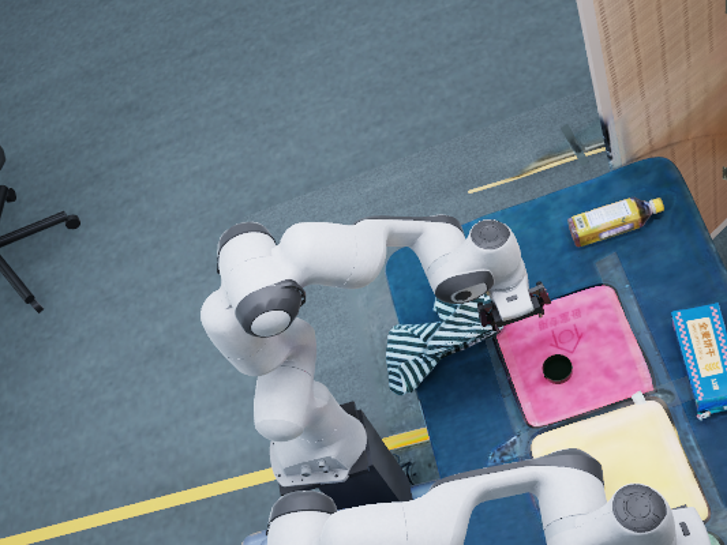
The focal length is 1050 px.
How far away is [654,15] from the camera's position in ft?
7.403

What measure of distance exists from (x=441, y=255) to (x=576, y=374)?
51.5 cm

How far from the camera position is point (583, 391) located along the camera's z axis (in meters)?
2.237

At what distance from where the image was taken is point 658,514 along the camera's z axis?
4.611 ft

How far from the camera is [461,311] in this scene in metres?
2.376

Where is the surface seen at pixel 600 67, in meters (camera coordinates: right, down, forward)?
(0.509, -0.440, 2.249)

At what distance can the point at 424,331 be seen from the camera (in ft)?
7.880

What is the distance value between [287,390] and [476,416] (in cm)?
49.8

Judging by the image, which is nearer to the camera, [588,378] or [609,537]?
[609,537]

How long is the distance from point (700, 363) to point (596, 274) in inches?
13.14

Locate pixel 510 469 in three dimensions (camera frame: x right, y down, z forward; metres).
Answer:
(0.212, 0.283, 1.505)

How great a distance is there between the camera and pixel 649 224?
2409 mm

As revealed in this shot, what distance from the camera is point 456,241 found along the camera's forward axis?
77.08 inches

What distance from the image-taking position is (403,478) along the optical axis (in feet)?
8.649

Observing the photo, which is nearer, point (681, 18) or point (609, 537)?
point (609, 537)

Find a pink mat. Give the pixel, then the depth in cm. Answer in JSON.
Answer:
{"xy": [617, 354], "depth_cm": 225.8}

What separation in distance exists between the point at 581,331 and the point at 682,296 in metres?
0.230

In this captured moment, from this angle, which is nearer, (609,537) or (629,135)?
(609,537)

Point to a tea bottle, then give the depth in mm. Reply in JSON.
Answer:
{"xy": [639, 214], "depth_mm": 2364}
